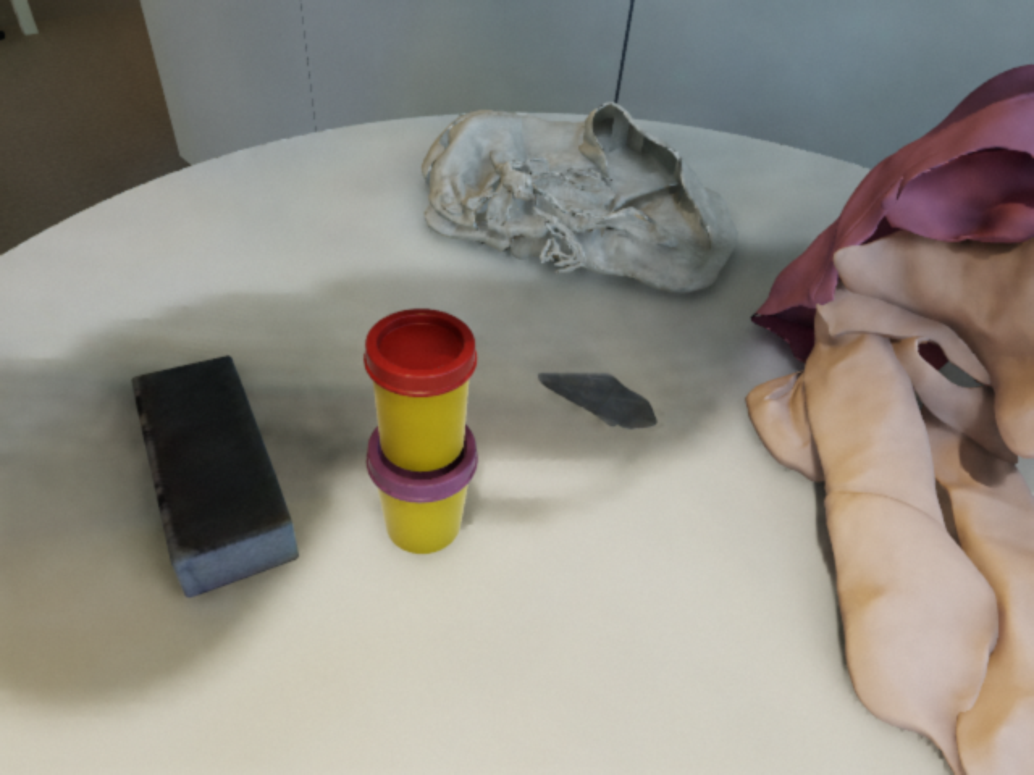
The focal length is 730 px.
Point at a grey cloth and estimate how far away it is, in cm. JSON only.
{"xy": [540, 209], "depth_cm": 50.9}
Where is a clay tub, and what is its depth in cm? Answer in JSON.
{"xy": [428, 373], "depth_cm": 26.5}
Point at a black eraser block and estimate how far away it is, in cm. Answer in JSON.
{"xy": [209, 544], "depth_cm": 30.6}
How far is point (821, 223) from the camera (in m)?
0.611
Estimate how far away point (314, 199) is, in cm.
57.5
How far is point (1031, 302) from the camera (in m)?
0.333
